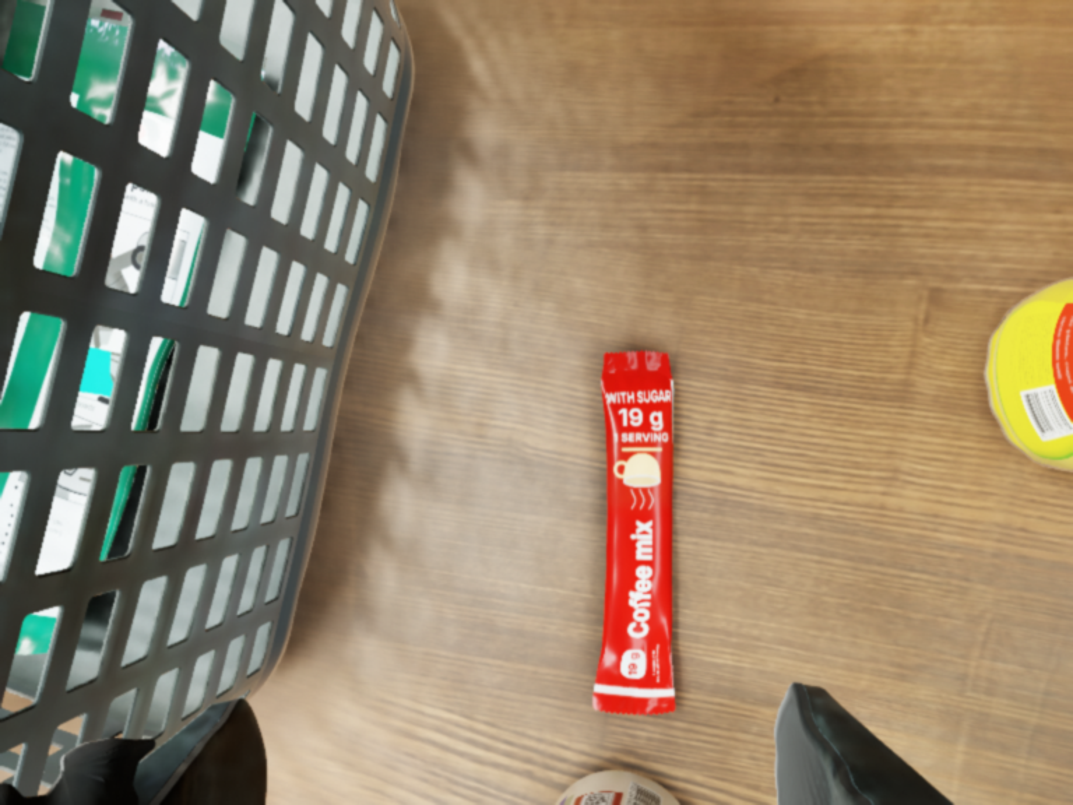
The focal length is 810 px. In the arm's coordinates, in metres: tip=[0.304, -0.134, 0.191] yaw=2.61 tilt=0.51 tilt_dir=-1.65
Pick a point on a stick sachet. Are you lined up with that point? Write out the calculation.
Stick sachet: at (646, 558)
Where the gripper would land: (662, 529)
Gap right in the image ≈ -0.007 m
Gap up in the image ≈ -0.012 m
Image right, in the arm's axes = (cos(yaw), sin(yaw)) = (cos(2.61), sin(2.61)) = (-0.862, 0.507)
Image up, in the arm's axes = (-sin(yaw), cos(yaw)) = (-0.507, -0.862)
Move = gap right × image right + gap up × image up = -0.007 × (-0.862, 0.507) + (-0.012) × (-0.507, -0.862) = (0.012, 0.007) m
Target = tip + move = (0.304, -0.134) + (0.012, 0.007) = (0.316, -0.127) m
Length of the move = √(0.012² + 0.007²) = 0.014 m
Lined up (within 0.02 m)? 0.014 < 0.02, so yes
